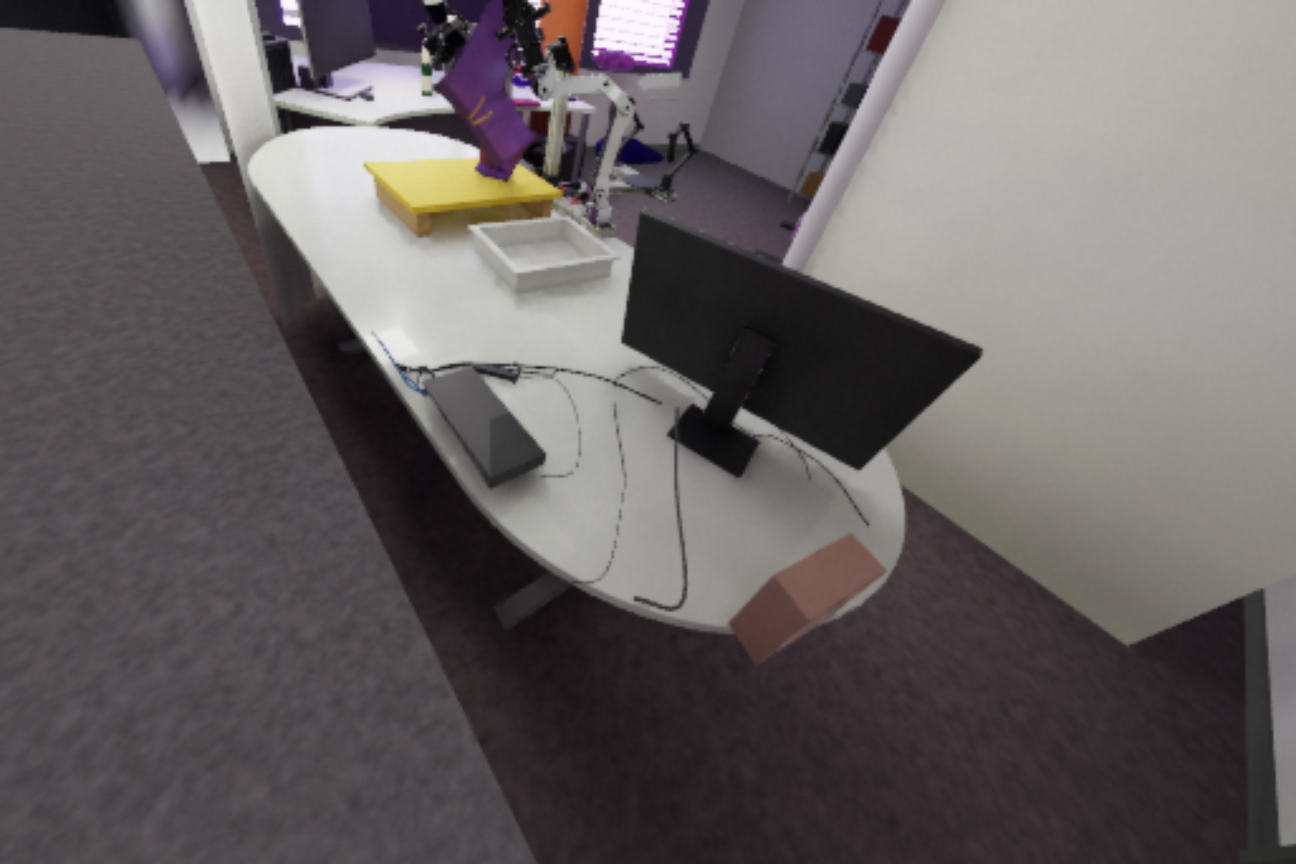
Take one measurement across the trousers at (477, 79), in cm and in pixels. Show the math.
True size ~ 22.5 cm
Opposite edges: (432, 87), (507, 75)
Apparent size = sqrt((507 - 432)**2 + (87 - 75)**2) = 76 px
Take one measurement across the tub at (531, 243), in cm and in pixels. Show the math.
True size ~ 36.5 cm
Opposite edges: (485, 261), (608, 245)
Apparent size = sqrt((608 - 485)**2 + (261 - 245)**2) = 124 px
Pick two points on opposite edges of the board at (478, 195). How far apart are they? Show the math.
True size ~ 58.2 cm
Opposite edges: (381, 199), (563, 192)
Apparent size = sqrt((563 - 381)**2 + (199 - 192)**2) = 182 px
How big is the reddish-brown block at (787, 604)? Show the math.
True size ~ 21.3 cm
Opposite edges: (737, 638), (868, 551)
Apparent size = sqrt((868 - 737)**2 + (638 - 551)**2) = 157 px
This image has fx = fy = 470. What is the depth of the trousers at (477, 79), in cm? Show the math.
Distance = focal length * true size / apparent size = 470 * 22.5 / 76 = 139.1 cm
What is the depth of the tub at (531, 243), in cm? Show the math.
Distance = focal length * true size / apparent size = 470 * 36.5 / 124 = 138.3 cm
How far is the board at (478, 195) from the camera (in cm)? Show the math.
Distance = focal length * true size / apparent size = 470 * 58.2 / 182 = 150.3 cm
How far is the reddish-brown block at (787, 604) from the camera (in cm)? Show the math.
Distance = focal length * true size / apparent size = 470 * 21.3 / 157 = 63.8 cm
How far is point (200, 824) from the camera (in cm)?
93.7
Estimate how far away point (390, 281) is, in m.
1.189
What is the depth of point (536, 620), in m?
1.345
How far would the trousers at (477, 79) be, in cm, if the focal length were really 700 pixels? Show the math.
Distance = focal length * true size / apparent size = 700 * 22.5 / 76 = 207.2 cm
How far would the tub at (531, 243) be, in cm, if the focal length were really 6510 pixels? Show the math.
Distance = focal length * true size / apparent size = 6510 * 36.5 / 124 = 1916.2 cm
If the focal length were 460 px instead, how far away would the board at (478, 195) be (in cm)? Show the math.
Distance = focal length * true size / apparent size = 460 * 58.2 / 182 = 147.1 cm
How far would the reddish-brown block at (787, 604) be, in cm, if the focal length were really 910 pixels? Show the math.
Distance = focal length * true size / apparent size = 910 * 21.3 / 157 = 123.5 cm
